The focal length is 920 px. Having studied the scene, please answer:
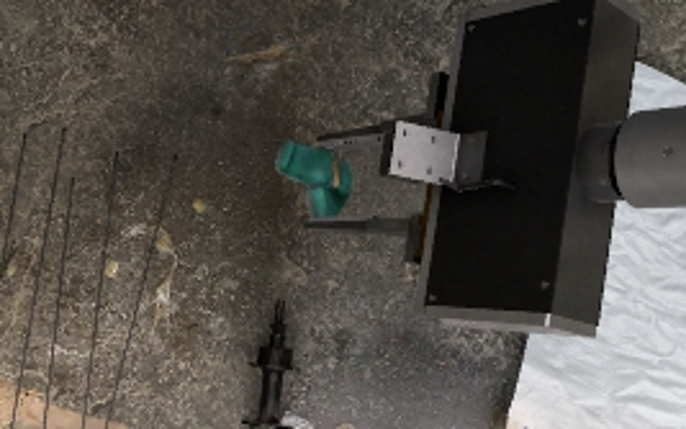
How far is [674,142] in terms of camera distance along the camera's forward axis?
0.412 m

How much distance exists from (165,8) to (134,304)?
0.248 meters

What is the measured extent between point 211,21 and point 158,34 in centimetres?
4.6

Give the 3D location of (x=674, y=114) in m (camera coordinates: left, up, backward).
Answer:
(-0.136, 0.040, -0.420)

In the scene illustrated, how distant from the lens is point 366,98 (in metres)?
0.790

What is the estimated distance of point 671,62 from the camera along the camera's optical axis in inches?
32.69

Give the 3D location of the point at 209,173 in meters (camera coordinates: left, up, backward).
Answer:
(0.111, 0.034, -0.762)

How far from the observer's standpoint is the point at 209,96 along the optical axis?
0.771 meters

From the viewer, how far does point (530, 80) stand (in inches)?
18.46

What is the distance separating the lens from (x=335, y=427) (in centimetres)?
74.6

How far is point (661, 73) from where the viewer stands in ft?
2.673

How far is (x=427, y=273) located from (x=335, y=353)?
0.288 m

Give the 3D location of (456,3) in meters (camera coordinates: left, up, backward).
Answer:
(-0.089, 0.172, -0.812)

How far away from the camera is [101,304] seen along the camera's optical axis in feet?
2.406

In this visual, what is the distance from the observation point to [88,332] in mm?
729

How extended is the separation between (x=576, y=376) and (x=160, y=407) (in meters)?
0.334
